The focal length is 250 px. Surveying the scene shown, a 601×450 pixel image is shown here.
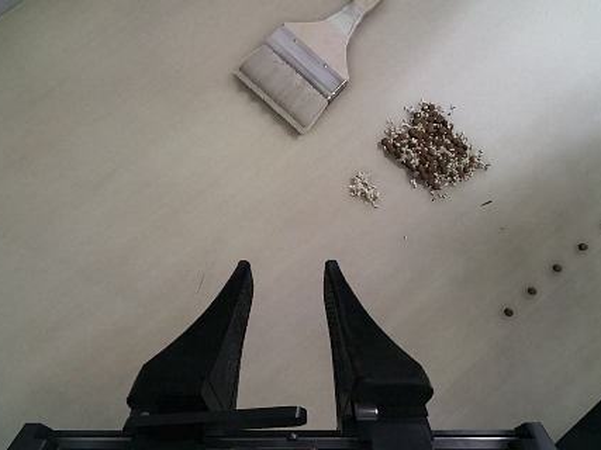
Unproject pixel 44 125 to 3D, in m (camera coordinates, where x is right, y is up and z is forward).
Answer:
(-0.266, 0.103, 0.251)

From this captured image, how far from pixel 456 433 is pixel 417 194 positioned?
0.22 meters

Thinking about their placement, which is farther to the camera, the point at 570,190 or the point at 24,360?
the point at 570,190

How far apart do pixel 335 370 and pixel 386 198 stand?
192mm

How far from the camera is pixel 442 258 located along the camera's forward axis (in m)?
0.26

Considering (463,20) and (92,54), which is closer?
(92,54)

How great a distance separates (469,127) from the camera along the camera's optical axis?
27.2 centimetres

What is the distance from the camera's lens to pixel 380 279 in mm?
258

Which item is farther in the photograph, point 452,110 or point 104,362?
point 452,110

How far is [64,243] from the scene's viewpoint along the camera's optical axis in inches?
9.66

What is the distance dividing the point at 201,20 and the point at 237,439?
356mm

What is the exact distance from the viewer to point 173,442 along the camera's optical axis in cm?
7.5

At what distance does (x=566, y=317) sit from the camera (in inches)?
10.39

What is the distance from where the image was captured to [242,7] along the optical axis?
26.8 cm

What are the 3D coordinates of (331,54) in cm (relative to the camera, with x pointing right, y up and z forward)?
(3.2, 17.8, 25.8)

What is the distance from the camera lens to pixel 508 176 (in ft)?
0.89

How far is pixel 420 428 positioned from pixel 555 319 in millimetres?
294
